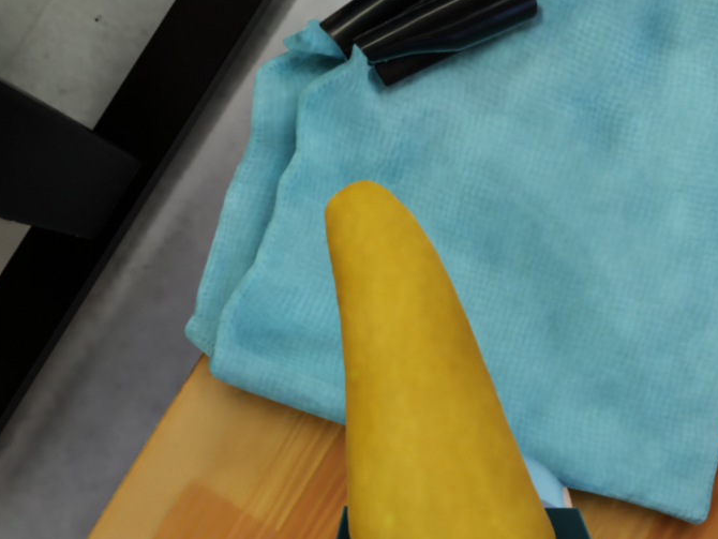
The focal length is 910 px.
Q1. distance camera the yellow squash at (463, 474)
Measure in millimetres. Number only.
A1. 154

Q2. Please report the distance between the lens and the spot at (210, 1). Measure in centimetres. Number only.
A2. 81.8

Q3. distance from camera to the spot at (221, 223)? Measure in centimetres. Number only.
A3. 26.6

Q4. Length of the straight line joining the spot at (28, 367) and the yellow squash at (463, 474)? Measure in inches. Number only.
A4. 28.5

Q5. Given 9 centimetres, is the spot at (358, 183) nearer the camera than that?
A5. no

